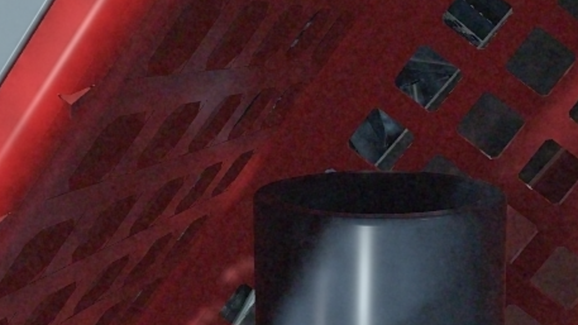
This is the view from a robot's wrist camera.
Question: Work out which of pixel (x=195, y=299) and pixel (x=262, y=281) is closer to the camera. Use a full sentence.
Answer: The nearer to the camera, of pixel (x=195, y=299) and pixel (x=262, y=281), is pixel (x=262, y=281).

Question: Work out which of pixel (x=146, y=17) and pixel (x=577, y=24) is closer to the camera. Use a full sentence.
Answer: The nearer to the camera, of pixel (x=146, y=17) and pixel (x=577, y=24), is pixel (x=146, y=17).

Question: Work out which of pixel (x=149, y=129) and pixel (x=94, y=304) is closer to the camera. Use a full sentence.
Answer: The nearer to the camera, of pixel (x=149, y=129) and pixel (x=94, y=304), is pixel (x=149, y=129).

Question: depth of pixel (x=472, y=129)
Use mm. Use a full sentence.
Answer: The range from the camera to pixel (x=472, y=129) is 543 millimetres.

